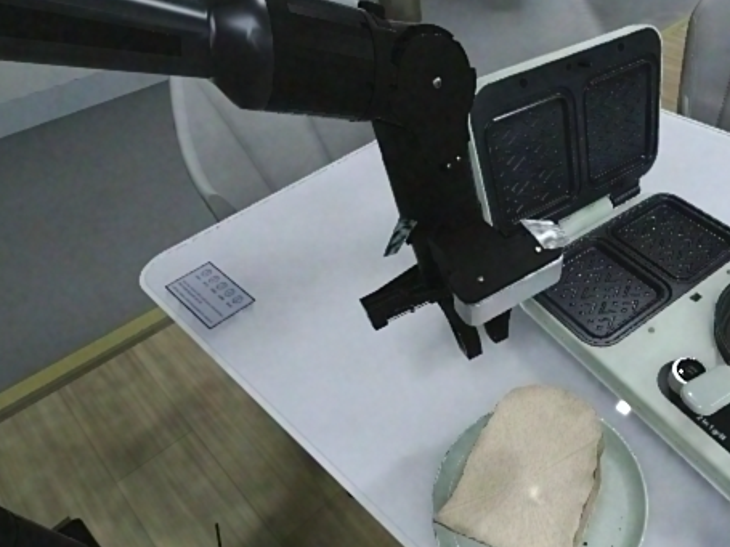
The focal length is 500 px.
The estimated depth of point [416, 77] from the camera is 29 centimetres.
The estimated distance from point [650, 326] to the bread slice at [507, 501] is 22 centimetres.
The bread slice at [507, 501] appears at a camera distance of 35 centimetres.
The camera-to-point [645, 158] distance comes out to 54 centimetres.
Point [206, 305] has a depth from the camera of 69 centimetres.
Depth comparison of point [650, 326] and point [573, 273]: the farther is point [573, 273].
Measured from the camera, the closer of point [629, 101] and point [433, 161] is point [433, 161].
